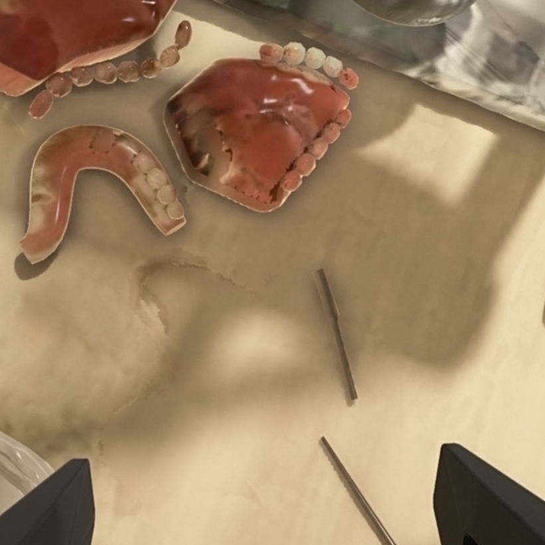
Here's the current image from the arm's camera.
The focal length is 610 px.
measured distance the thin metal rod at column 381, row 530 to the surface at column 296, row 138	130 mm
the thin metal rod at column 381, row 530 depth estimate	201 mm
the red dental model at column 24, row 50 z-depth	192 mm
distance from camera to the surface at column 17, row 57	193 mm
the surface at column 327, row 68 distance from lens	205 mm
